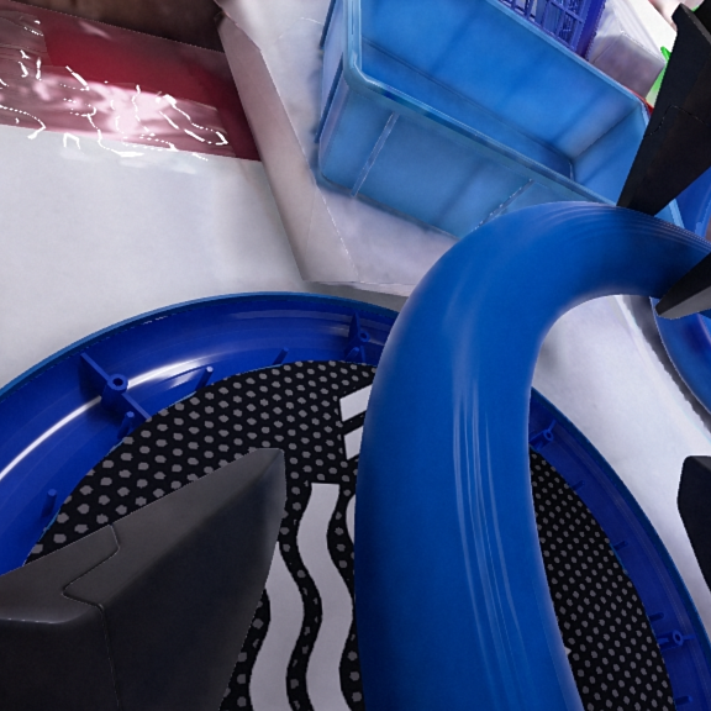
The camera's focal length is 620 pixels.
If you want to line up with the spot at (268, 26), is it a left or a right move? left
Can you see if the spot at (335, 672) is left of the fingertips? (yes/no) yes
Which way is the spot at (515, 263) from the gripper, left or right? right
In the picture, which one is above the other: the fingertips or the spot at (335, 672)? the fingertips
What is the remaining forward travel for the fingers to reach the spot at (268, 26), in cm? 27.5
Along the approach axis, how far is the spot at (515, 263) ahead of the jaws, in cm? 6.0
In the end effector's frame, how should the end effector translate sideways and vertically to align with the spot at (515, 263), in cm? 1.2 to the right / 2.8 up
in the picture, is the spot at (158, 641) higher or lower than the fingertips lower
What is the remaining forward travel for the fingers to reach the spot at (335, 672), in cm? 4.8
